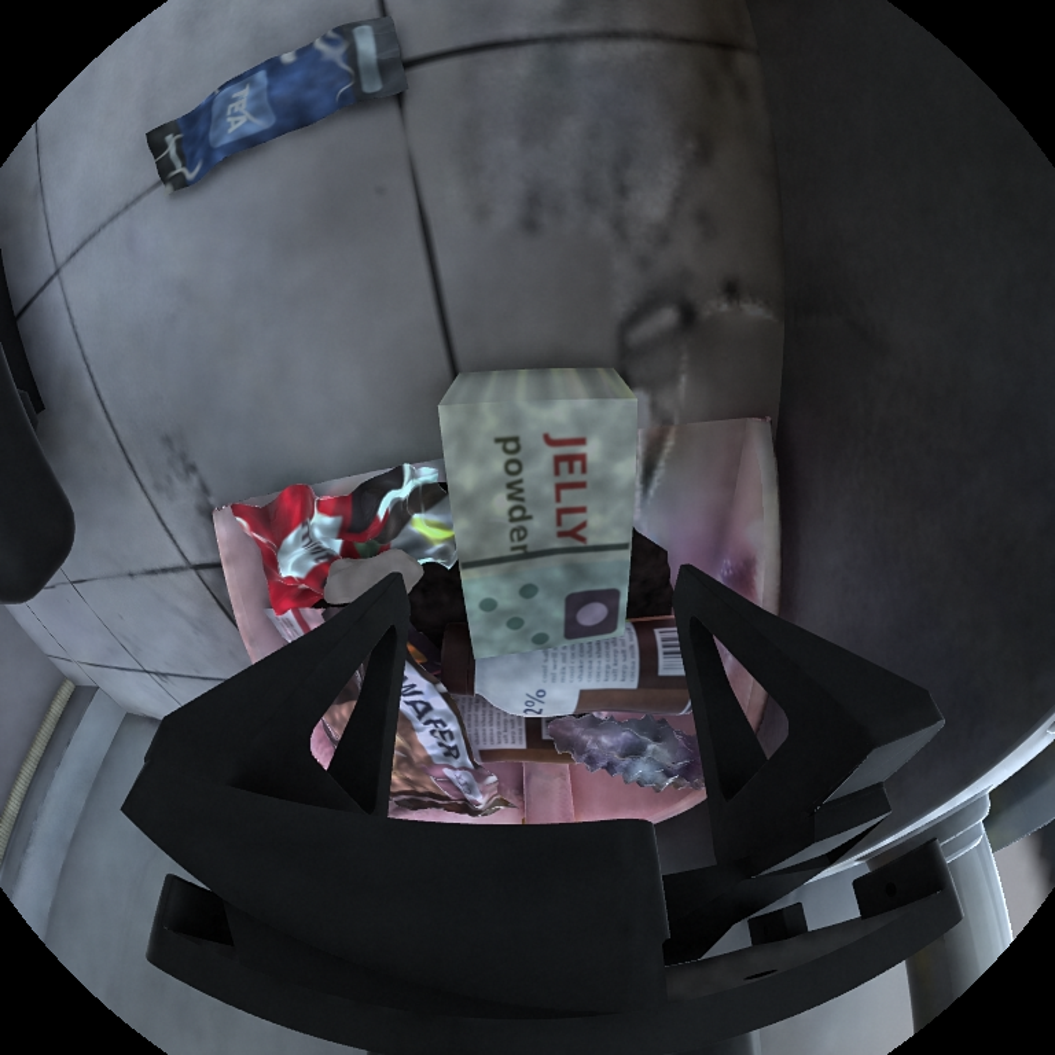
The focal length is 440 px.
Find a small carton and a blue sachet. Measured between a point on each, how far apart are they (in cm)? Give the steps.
Small carton: at (535, 507), depth ≈ 14.4 cm
Blue sachet: at (359, 58), depth ≈ 7.8 cm
Offset across the image ≈ 16.2 cm
Depth offset = 14.4 - 7.8 = 6.6 cm
Distance = √(offset across the image² + depth offset²) = √(16.2² + 6.6²) = 17.5 cm
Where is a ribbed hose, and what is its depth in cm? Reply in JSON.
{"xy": [66, 693], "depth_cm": 35.0}
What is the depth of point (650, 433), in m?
0.174
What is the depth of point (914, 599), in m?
0.089
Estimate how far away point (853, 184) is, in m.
0.073
